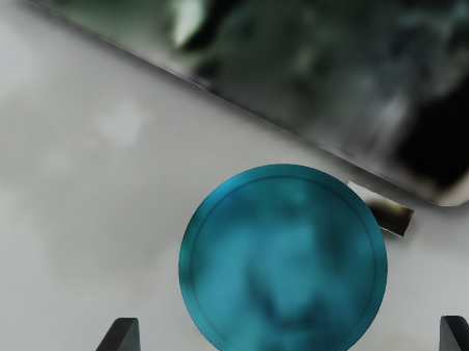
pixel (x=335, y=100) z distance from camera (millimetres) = 288
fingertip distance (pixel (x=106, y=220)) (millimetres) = 135
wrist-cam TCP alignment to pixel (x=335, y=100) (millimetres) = right: 19, up: 56
